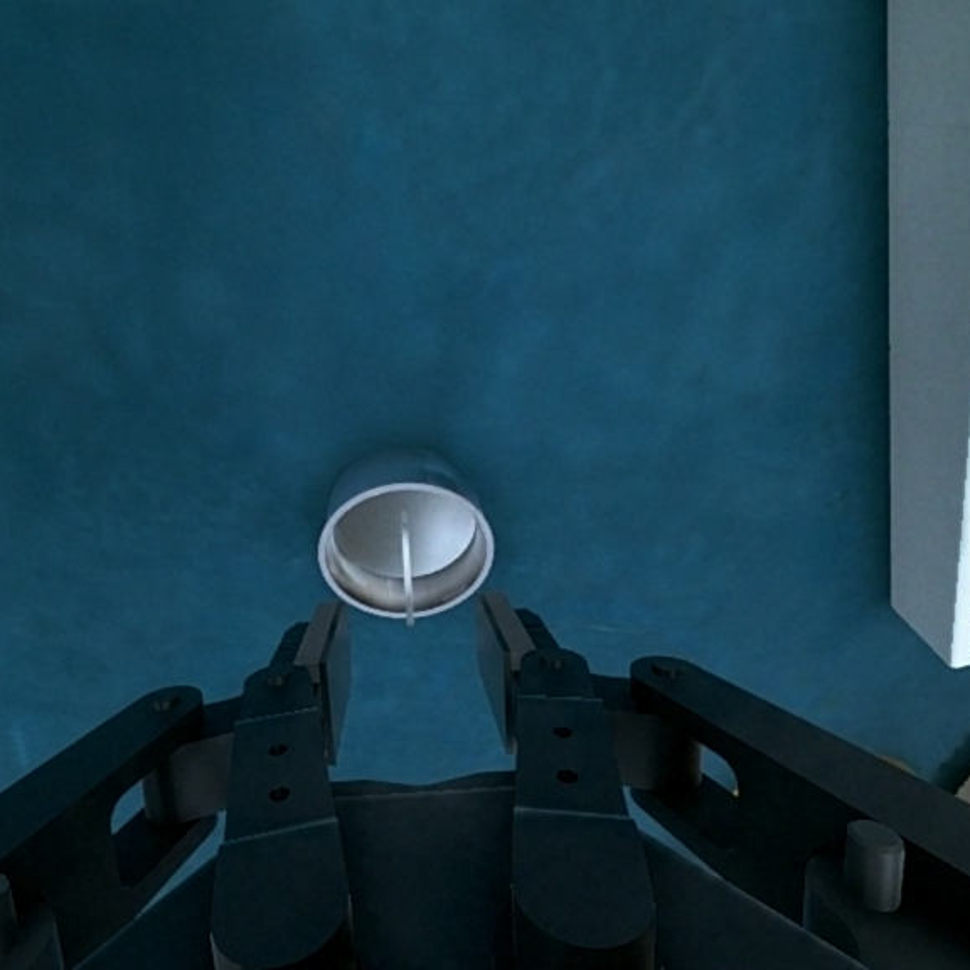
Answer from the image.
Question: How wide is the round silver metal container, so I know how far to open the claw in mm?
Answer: 50mm

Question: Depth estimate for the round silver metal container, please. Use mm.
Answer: 182mm

